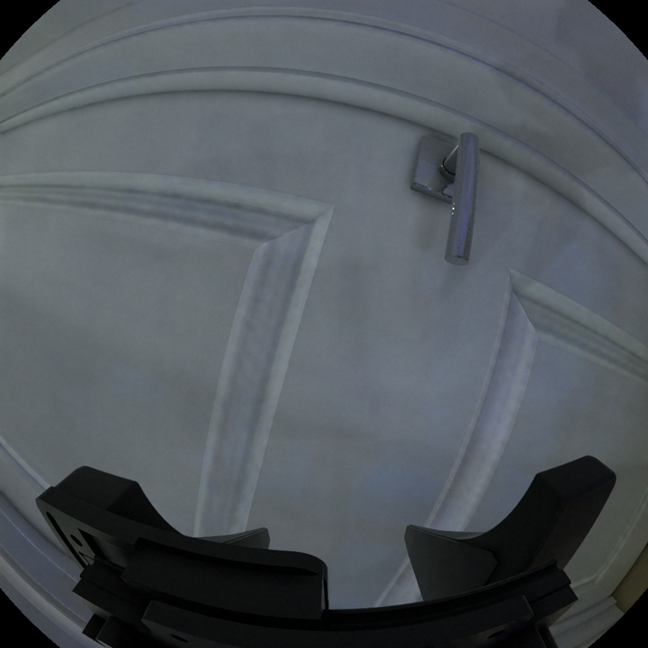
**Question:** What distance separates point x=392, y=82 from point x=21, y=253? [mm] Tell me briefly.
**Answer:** Straight-line distance, point x=392, y=82 to point x=21, y=253: 519 mm.

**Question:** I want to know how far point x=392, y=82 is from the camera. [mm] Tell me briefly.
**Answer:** By my estimate, point x=392, y=82 is 198 mm from the camera.

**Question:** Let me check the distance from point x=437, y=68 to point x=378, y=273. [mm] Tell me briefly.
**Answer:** As the crow flies, point x=437, y=68 to point x=378, y=273 is 196 mm.

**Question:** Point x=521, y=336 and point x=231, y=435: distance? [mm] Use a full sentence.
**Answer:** The real-world distance between point x=521, y=336 and point x=231, y=435 is approximately 296 mm.

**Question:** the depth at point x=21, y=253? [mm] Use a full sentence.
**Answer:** The estimated depth of point x=21, y=253 from the camera is 242 mm.

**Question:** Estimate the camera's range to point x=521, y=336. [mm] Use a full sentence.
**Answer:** In this image, the depth of point x=521, y=336 is roughly 241 mm.

